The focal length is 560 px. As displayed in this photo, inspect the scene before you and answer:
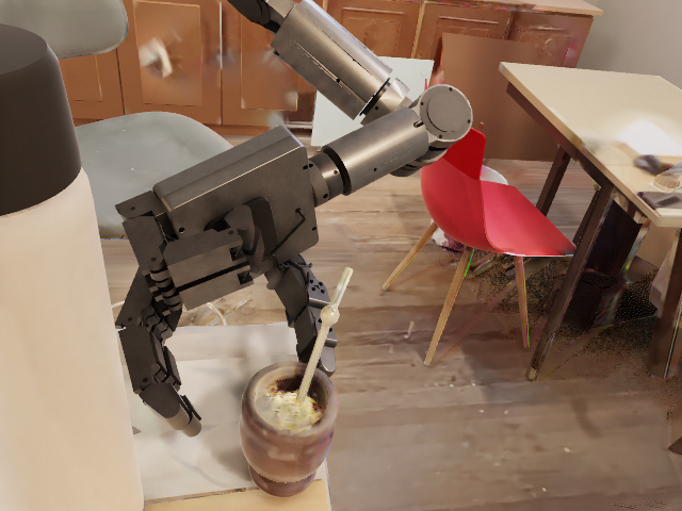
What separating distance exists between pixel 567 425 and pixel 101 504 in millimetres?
1612

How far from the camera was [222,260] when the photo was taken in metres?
0.407

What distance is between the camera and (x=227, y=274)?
417 millimetres

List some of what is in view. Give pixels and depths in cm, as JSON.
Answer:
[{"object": "red chair", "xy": [500, 209], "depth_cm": 186.3}, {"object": "metal straw", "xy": [327, 312], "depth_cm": 41.3}]

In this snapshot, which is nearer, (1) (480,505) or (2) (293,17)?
(2) (293,17)

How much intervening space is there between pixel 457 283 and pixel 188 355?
126.1cm

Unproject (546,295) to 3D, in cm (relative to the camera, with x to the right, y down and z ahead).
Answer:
(79.2, 15.4, 217.3)

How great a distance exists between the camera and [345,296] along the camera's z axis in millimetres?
2027

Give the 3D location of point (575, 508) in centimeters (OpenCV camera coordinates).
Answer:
(61.0, 65.7, 146.2)

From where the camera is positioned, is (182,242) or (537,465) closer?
(182,242)

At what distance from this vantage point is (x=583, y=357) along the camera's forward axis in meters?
1.921

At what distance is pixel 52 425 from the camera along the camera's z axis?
0.906 feet

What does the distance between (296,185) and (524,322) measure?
1.553 metres

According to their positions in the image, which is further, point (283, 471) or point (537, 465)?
point (537, 465)

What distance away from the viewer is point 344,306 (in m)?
1.985

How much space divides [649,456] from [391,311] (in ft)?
2.908

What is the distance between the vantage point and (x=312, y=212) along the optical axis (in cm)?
50.7

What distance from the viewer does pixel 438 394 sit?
171.4cm
